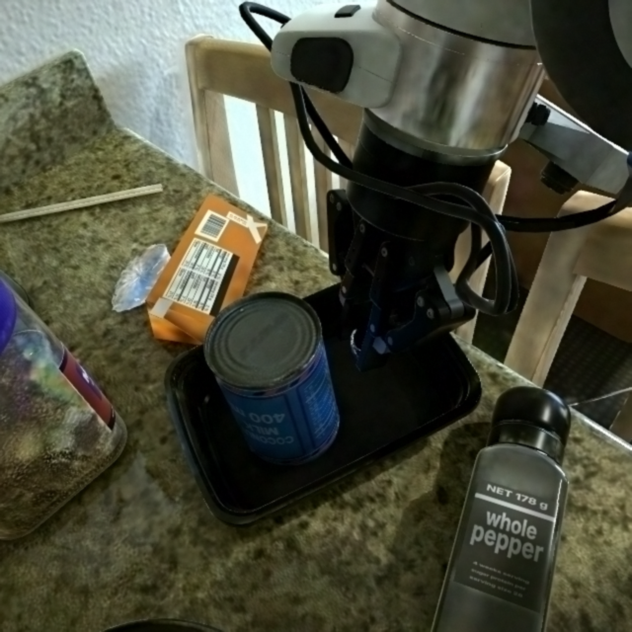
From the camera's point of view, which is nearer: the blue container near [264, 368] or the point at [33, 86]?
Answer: The blue container near [264, 368].
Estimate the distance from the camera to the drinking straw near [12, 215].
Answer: 65.9 cm.
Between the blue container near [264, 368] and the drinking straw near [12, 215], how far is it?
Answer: 45.8 cm.
